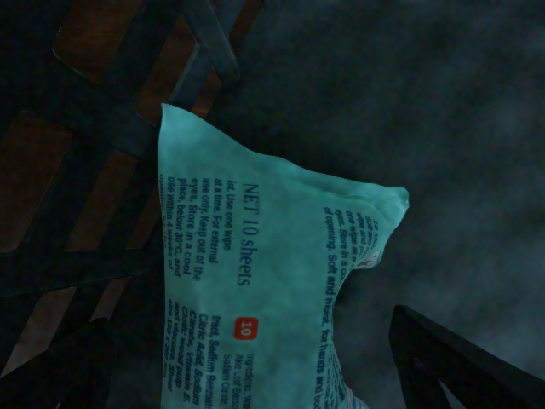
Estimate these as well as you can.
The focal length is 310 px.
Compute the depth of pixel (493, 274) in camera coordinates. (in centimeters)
Maybe 11.6 cm.
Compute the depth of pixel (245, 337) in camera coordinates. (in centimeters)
Maybe 6.6 cm.
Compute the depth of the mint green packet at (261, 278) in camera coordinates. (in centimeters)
Maybe 6.6 cm.
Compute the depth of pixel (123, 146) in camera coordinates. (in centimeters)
Maybe 7.4 cm.
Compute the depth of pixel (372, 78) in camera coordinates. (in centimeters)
Maybe 12.5 cm.
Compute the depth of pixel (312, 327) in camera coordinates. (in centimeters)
Maybe 6.7 cm.
